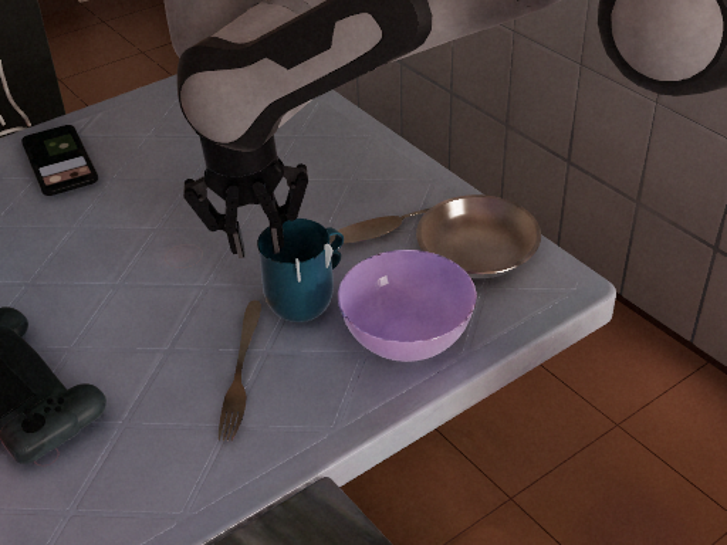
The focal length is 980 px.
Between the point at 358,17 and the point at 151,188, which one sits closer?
the point at 358,17

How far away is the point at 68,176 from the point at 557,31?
1.16m

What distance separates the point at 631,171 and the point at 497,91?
41.4 cm

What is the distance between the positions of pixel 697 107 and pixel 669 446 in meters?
0.67

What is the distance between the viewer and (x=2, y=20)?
1.72m

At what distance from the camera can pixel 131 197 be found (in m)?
1.34

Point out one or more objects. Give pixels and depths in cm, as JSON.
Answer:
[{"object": "small metal dish", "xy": [497, 246], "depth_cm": 122.8}, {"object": "metal fork", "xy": [254, 310], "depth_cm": 115.6}, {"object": "phone", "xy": [48, 148], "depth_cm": 142.0}, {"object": "dark teal mug", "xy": [304, 249], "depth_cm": 115.7}, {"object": "purple bowl", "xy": [428, 291], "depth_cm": 113.9}, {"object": "metal spoon", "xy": [388, 226], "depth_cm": 126.5}]

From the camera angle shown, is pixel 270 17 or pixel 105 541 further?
pixel 105 541

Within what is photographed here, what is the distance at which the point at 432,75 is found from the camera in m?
2.53

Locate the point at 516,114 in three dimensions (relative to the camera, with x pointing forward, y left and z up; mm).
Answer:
(2319, -361, 375)

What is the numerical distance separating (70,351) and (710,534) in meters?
1.25

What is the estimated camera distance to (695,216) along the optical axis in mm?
1996

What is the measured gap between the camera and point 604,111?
2.08m

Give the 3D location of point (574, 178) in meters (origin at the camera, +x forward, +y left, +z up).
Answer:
(2.247, -0.483, 0.216)

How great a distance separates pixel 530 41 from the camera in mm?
2175

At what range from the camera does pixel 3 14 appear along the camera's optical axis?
171.5 centimetres

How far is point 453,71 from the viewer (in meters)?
2.45

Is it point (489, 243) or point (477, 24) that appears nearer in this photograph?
point (477, 24)
